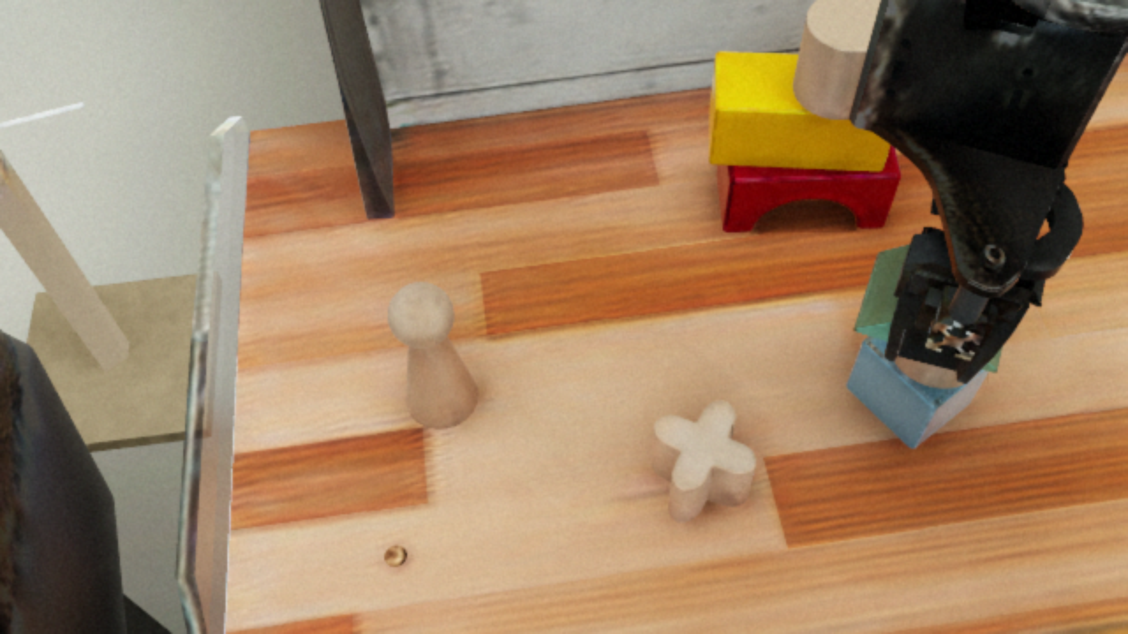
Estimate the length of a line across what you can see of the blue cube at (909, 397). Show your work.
Real span: about 3.6 cm
Edges: (847, 379), (958, 412)
Span in the image = sqrt((958 - 847)^2 + (412 - 379)^2) = 116 px
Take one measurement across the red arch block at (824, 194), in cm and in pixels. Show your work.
Real span: about 6.3 cm
Edges: (719, 207), (898, 185)
Span in the image = sqrt((898 - 719)^2 + (207 - 185)^2) = 180 px
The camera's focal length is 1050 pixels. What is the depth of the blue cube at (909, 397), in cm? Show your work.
Depth = focal length * real span / span in the image = 1050 * 3.6 / 116 = 32.6 cm
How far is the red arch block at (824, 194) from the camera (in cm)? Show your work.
Depth = focal length * real span / span in the image = 1050 * 6.3 / 180 = 36.8 cm
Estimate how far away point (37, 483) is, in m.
0.546
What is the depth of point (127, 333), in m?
1.009
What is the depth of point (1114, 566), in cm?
31.8
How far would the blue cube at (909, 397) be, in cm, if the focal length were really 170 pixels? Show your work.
Depth = focal length * real span / span in the image = 170 * 3.6 / 116 = 5.3 cm
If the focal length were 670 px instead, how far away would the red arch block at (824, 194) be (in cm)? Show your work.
Depth = focal length * real span / span in the image = 670 * 6.3 / 180 = 23.4 cm
